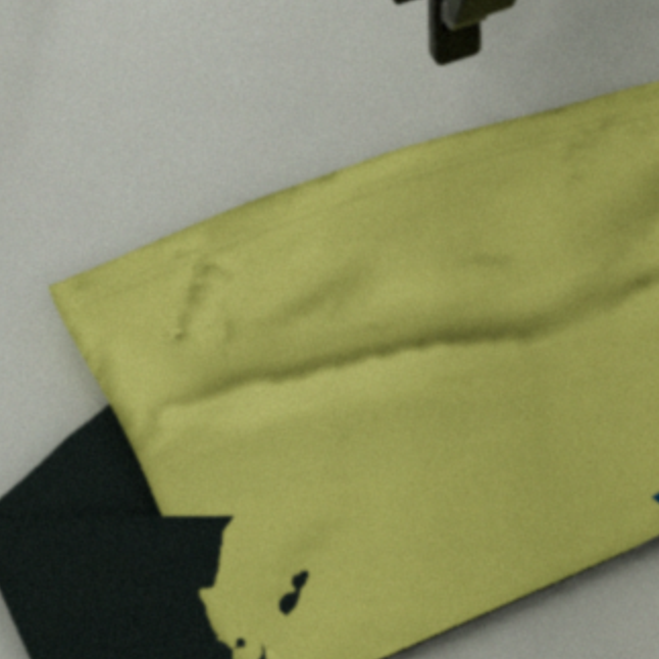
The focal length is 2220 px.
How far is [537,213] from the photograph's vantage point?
987mm

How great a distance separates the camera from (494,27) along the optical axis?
1.092 meters

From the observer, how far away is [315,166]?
1035 mm

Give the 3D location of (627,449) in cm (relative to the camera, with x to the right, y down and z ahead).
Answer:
(12.2, 4.9, 90.9)

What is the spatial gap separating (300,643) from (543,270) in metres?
0.207

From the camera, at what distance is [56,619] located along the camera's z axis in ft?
2.852

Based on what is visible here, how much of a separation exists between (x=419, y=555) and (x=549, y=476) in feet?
0.211

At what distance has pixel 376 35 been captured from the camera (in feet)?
3.577

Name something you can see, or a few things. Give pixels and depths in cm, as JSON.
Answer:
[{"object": "yellow cloth", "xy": [388, 431], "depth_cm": 91.6}]

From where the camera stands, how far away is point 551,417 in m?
0.918

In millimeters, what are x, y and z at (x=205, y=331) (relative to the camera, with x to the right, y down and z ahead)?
(-53, 1, 951)

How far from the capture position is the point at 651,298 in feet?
3.137

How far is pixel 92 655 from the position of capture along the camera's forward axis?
2.825 feet
